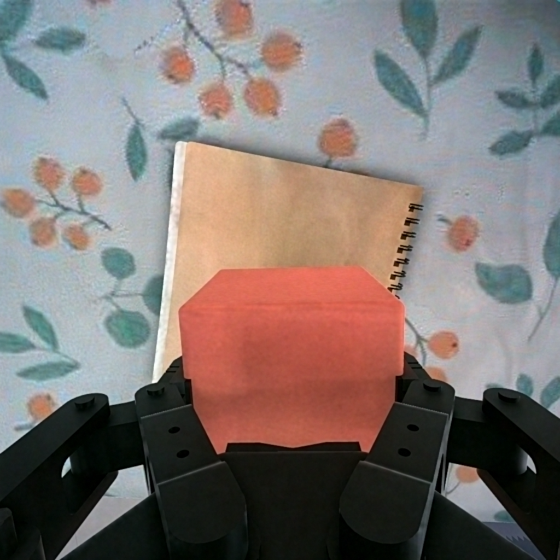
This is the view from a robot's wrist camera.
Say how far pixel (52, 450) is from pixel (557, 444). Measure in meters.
Somewhere around 0.112 meters.
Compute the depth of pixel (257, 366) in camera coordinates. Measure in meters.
Depth: 0.116 meters.
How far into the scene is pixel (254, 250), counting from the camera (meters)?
About 0.232 meters from the camera.
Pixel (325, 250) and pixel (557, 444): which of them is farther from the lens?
It's pixel (325, 250).
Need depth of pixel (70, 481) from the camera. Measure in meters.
Approximately 0.101 meters.
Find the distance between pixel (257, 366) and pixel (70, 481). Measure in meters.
Best guess: 0.060 meters.
